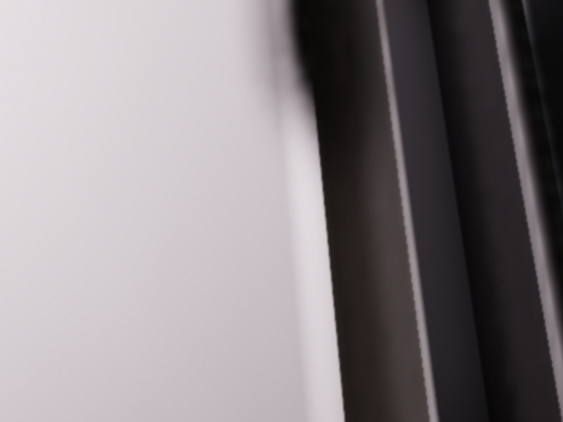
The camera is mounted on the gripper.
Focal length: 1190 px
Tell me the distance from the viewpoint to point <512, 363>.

69 mm

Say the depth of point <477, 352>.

74 mm

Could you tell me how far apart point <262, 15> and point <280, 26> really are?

2 mm

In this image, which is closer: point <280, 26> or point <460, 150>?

point <460, 150>

